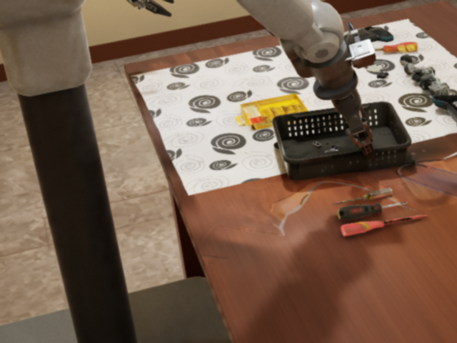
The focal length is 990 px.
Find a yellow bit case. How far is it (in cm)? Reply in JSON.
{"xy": [284, 104], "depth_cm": 215.2}
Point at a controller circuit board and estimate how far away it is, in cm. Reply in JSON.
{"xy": [422, 73], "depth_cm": 218.6}
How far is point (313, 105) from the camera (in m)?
2.14
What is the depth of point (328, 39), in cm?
159.1
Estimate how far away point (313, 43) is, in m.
1.58
